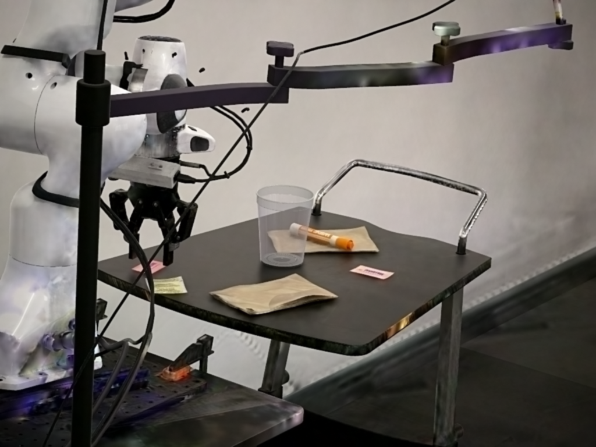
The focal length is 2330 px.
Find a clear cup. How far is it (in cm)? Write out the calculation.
Pixel: (284, 206)
Edges: (285, 185), (285, 268)
Span in the image = 268 − 185 = 83 px
True span ≈ 13.7 cm
Distance from the camera = focal length × true span / span in the image = 2330 × 13.7 / 83 = 384.6 cm
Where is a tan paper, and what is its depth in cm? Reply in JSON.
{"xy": [307, 294], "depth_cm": 351.0}
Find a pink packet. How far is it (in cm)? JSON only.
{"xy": [368, 270], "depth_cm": 364.1}
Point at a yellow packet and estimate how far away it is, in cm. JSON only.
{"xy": [176, 287], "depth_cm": 351.6}
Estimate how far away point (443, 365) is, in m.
3.750
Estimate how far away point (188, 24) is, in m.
4.754
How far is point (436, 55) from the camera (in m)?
2.899
